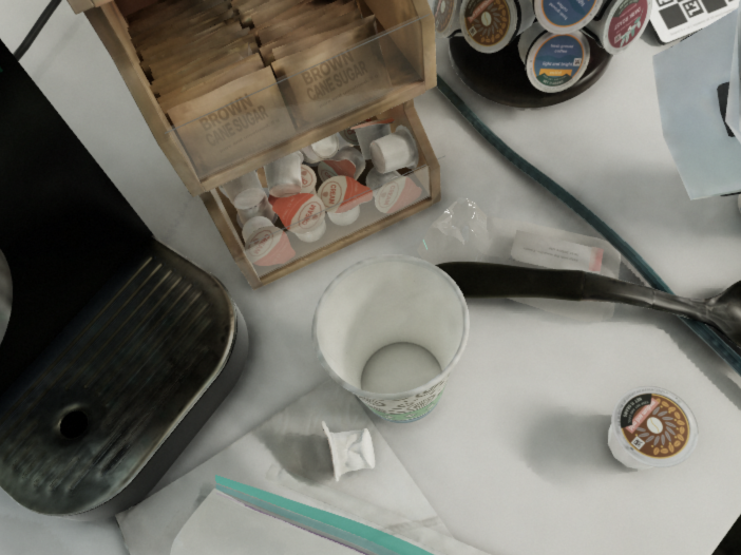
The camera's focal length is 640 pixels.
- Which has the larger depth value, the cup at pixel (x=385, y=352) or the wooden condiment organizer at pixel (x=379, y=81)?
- the cup
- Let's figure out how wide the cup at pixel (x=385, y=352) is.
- 3.4 inches
